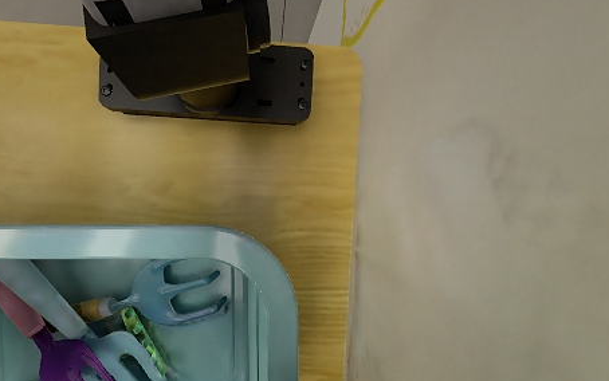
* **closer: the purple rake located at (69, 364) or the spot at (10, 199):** purple rake located at (69, 364)
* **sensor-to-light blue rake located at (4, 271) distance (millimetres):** 179
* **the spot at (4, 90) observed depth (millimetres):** 238
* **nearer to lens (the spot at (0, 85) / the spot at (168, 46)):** spot at (168, 46)
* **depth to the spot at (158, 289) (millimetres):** 236
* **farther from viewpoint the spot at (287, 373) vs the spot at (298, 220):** spot at (298, 220)
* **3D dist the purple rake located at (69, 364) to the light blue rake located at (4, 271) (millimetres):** 99
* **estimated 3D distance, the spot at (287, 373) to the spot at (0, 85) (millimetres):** 379
